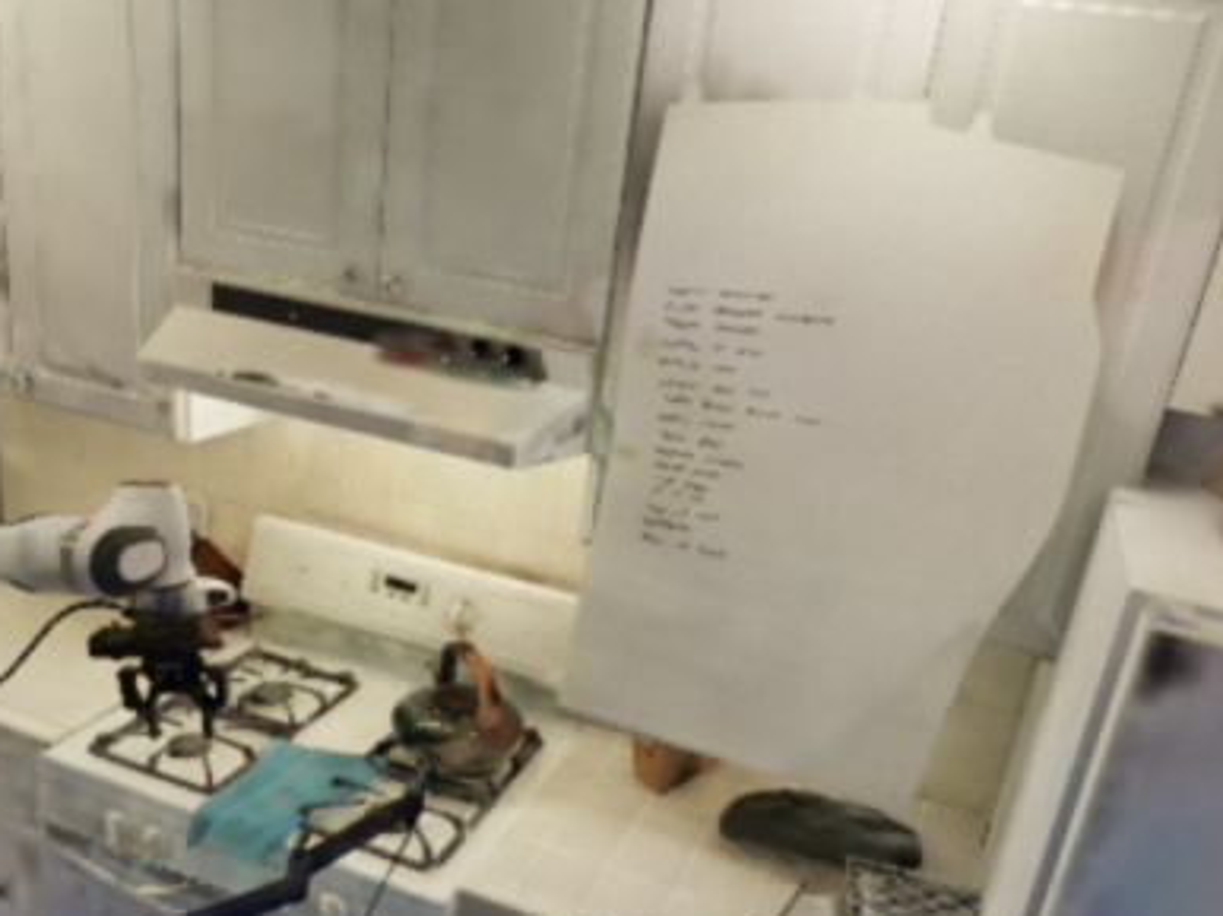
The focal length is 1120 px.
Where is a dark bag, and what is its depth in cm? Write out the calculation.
Pixel: (819, 825)
Edge pixels: (719, 815), (921, 847)
Span in pixels = √((921 − 719)² + (847 − 815)²) = 205 px
True span ≈ 33.4 cm
Depth = focal length × true span ÷ span in pixels = 1120 × 33.4 ÷ 205 = 182.5 cm
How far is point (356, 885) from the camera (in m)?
1.679
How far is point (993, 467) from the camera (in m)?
1.488
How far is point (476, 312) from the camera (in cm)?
171.6
